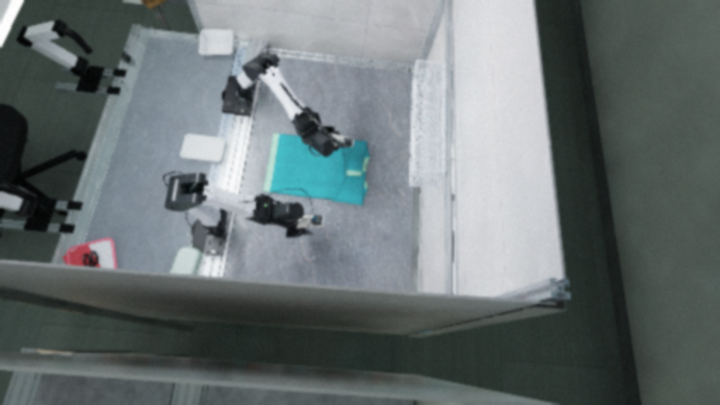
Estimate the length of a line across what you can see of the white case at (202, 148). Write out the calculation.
Actual span ≈ 17.1 cm
Opposite edges: (181, 146), (224, 151)
Apparent span = √((224 - 181)² + (151 - 146)²) = 43 px
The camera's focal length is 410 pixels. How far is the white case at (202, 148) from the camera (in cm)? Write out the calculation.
Distance from the camera = focal length × actual span / apparent span = 410 × 17.1 / 43 = 163.0 cm
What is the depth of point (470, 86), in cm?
121.0
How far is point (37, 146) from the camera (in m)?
2.42
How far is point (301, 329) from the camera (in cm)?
219.4
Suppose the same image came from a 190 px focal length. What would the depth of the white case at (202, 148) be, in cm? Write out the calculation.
Distance from the camera = focal length × actual span / apparent span = 190 × 17.1 / 43 = 75.6 cm
